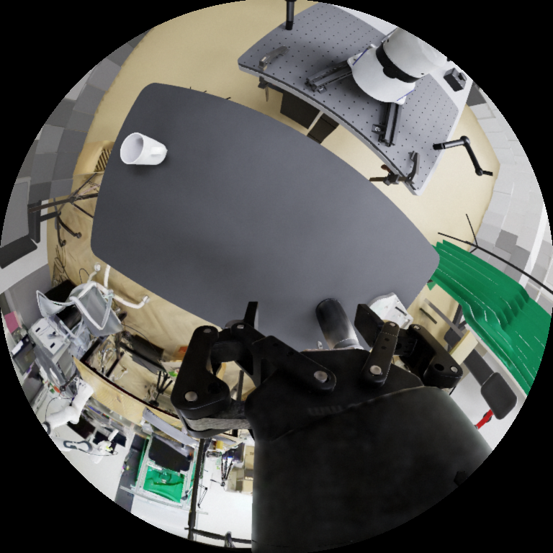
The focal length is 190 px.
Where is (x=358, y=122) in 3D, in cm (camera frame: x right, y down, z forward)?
(21.5, -40.1, 35.4)

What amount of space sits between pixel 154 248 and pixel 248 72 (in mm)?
614

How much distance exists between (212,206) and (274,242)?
20.9 centimetres

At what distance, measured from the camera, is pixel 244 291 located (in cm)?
61.0

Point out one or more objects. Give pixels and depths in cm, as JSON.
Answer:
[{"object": "white mug", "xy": [145, 148], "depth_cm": 31.2}, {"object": "tall lidded container", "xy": [340, 325], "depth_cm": 50.3}]

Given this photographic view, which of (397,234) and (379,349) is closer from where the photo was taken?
(379,349)

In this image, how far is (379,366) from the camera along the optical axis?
0.227 feet

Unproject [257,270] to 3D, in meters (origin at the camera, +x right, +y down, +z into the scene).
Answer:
(-0.058, -0.019, 0.581)

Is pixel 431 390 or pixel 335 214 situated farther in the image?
pixel 335 214

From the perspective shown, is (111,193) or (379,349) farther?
(111,193)

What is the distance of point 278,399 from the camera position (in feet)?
0.201

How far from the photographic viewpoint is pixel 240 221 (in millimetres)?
517

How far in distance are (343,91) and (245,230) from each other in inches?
19.52

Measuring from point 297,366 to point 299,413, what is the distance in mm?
21

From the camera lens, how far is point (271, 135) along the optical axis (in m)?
0.419

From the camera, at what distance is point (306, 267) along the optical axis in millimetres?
582

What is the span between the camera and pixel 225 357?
4.06 inches

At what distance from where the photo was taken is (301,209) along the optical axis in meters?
0.510
